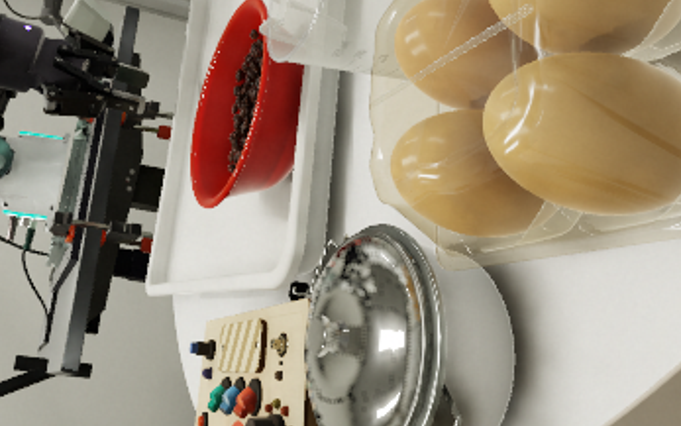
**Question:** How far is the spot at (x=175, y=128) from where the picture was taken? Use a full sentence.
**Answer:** Measured from the camera, the spot at (x=175, y=128) is 79.1 centimeters away.

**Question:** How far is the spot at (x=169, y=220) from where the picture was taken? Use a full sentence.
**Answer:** Measured from the camera, the spot at (x=169, y=220) is 76.9 centimeters away.

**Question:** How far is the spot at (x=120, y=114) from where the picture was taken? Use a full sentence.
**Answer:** Measured from the camera, the spot at (x=120, y=114) is 91.7 centimeters away.

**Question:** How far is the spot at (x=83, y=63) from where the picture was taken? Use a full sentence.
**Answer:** Measured from the camera, the spot at (x=83, y=63) is 62.2 centimeters away.

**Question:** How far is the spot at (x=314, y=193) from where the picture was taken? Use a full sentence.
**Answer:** Measured from the camera, the spot at (x=314, y=193) is 39.7 centimeters away.

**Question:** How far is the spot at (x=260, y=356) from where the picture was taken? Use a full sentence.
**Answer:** Measured from the camera, the spot at (x=260, y=356) is 38.2 centimeters away.

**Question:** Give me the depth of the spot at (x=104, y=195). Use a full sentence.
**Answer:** Looking through the camera, the spot at (x=104, y=195) is about 87.5 centimeters away.

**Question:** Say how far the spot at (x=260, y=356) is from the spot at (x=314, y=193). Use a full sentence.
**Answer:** A string stretched from the spot at (x=260, y=356) to the spot at (x=314, y=193) would measure 10.7 centimeters.

